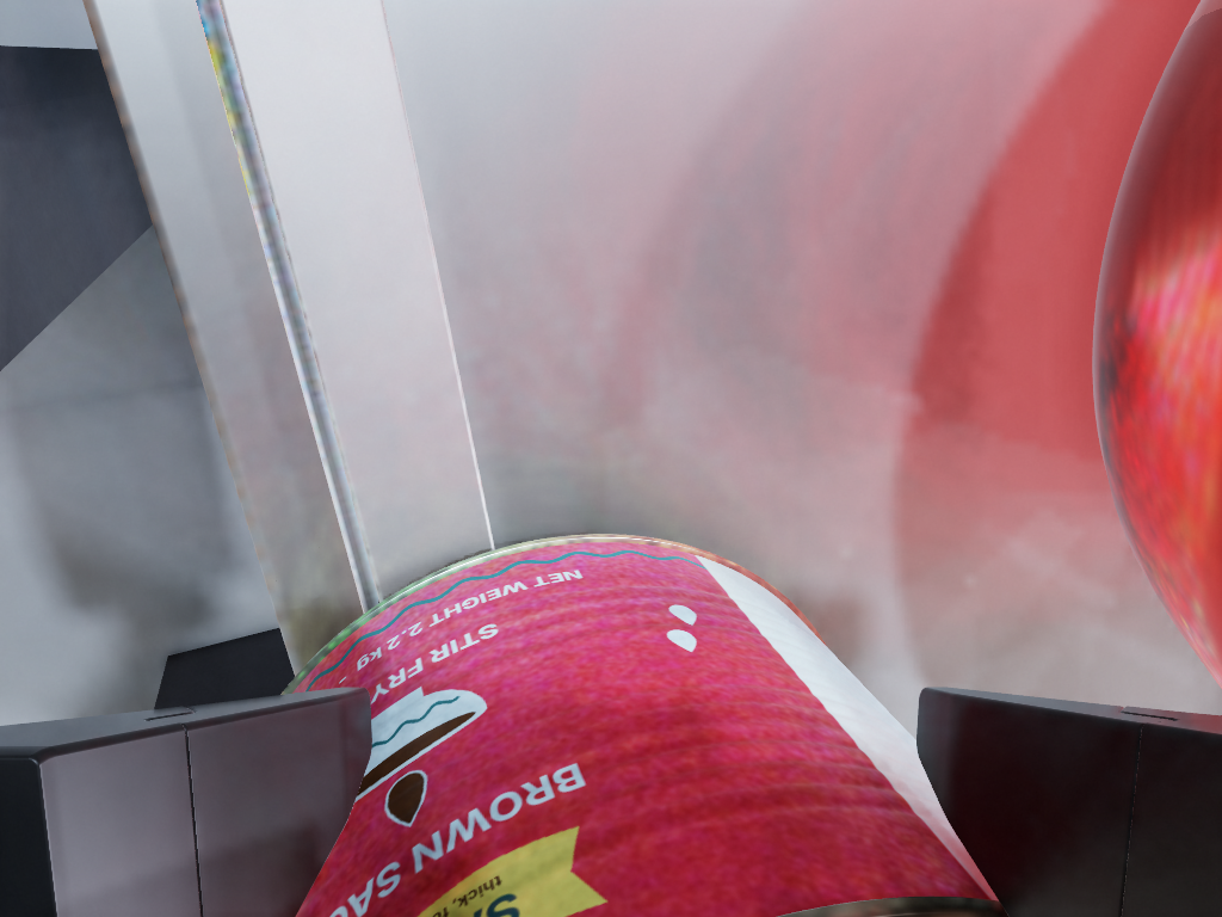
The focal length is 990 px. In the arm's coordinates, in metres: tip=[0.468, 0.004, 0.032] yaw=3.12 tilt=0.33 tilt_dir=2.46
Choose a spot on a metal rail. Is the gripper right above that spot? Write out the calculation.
Metal rail: pixel (314, 235)
Where the gripper would land: (522, 462)
Offset right in the image: about -0.042 m
Offset up in the image: about 0.059 m
Image right, in the arm's axes = (cos(yaw), sin(yaw)) = (cos(3.12), sin(3.12)) = (-1.000, 0.022)
Image up, in the arm's axes = (-sin(yaw), cos(yaw)) = (-0.022, -1.000)
Move = offset right * image right + offset up * image up = -0.042 * (-1.000, 0.022) + 0.059 * (-0.022, -1.000) = (0.041, -0.060) m
Target = tip + move = (0.468, 0.004) + (0.041, -0.060) = (0.509, -0.056) m
Length of the move = sqrt(0.041^2 + (-0.060)^2) = 0.073 m
Lined up (within 0.02 m)? 0.073 >= 0.02, so no
